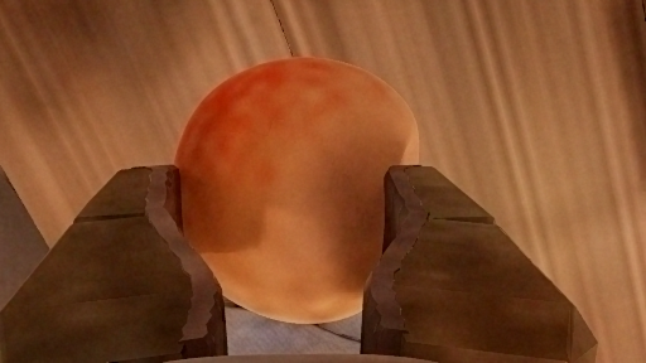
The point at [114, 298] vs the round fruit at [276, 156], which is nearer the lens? The point at [114, 298].
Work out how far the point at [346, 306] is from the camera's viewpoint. About 18.1 cm.
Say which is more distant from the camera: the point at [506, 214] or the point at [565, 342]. The point at [506, 214].
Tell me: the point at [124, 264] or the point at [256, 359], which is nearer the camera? The point at [256, 359].
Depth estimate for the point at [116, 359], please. About 9.6 cm.
